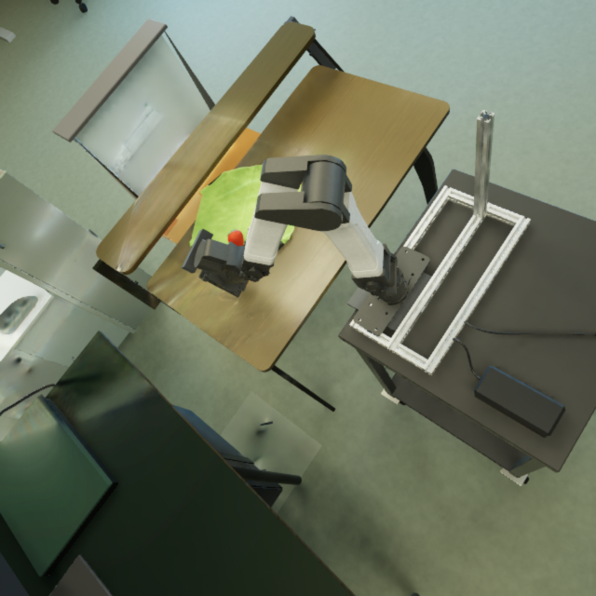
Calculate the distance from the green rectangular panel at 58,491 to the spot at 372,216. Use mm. 1023 millimetres
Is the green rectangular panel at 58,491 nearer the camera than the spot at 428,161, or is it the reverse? The green rectangular panel at 58,491
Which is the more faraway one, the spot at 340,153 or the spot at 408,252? The spot at 340,153
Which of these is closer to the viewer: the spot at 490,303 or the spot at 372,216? The spot at 490,303
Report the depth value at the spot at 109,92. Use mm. 1234 millimetres
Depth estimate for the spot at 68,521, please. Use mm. 1137 millimetres
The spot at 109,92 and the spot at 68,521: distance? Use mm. 1073 millimetres
